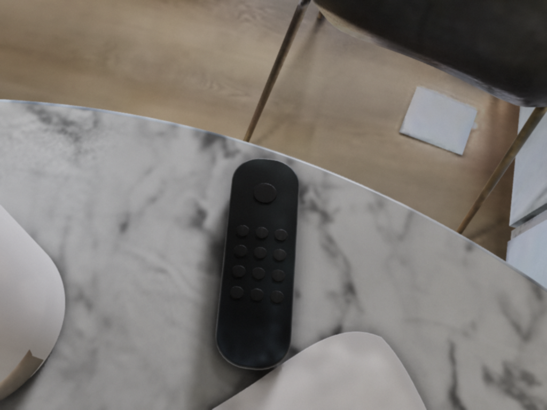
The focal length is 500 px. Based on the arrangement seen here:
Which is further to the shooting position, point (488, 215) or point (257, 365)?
point (488, 215)

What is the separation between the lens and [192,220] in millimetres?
272

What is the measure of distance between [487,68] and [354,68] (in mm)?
605

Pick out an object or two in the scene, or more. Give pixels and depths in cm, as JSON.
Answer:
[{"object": "black remote", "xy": [267, 186], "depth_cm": 26.4}, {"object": "paper", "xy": [438, 111], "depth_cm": 118.4}]

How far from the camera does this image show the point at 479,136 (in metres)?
1.170

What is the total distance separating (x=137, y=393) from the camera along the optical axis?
0.782 feet

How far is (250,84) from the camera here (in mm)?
1173

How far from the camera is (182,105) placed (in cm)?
113.7

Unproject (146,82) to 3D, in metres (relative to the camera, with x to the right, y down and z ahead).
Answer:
(-0.291, -0.281, 1.152)

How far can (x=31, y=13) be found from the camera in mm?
1197

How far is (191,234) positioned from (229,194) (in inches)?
1.21

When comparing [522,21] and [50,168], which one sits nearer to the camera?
[50,168]

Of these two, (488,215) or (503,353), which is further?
(488,215)

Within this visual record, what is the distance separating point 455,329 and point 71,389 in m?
0.193

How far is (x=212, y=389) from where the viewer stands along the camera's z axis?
0.241 meters

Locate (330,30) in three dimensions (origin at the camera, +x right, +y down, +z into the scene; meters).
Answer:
(0.143, -0.435, 1.250)

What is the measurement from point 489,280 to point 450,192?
0.885m

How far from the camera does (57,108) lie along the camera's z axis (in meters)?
0.291
